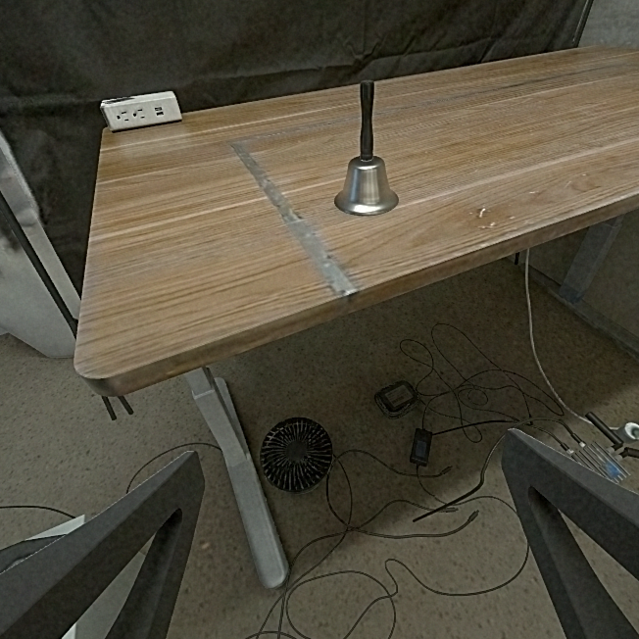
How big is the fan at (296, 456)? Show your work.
Physical span ≈ 20.6 cm
Edge pixels: (296, 417), (296, 494)
Span in pixels = 494 - 417 = 77 px
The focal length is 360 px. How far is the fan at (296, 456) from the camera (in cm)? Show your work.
Depth = focal length * physical span / span in pixels = 360 * 20.6 / 77 = 96.3 cm
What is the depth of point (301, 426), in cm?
106.1
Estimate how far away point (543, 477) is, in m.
0.083
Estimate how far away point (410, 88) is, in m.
0.859
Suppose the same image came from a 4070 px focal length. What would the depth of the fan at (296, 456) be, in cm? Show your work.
Depth = focal length * physical span / span in pixels = 4070 * 20.6 / 77 = 1088.9 cm
